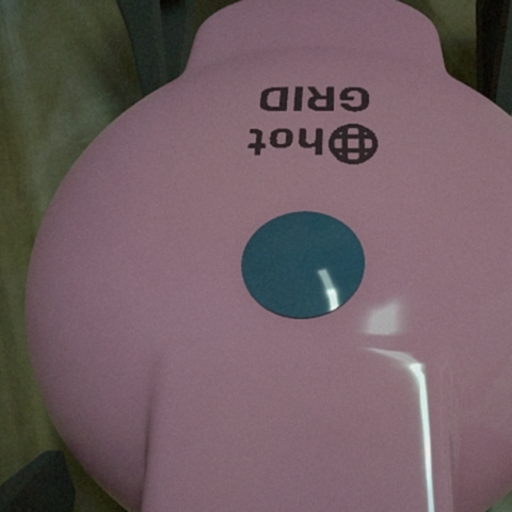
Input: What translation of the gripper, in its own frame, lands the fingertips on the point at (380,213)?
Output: 0.012m to the right, 0.048m up and 0.018m forward
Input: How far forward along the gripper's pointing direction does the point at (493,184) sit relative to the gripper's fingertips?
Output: 0.026m
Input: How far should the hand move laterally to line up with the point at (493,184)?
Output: 0.034m to the right
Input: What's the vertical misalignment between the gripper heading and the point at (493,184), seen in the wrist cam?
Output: 0.050m up
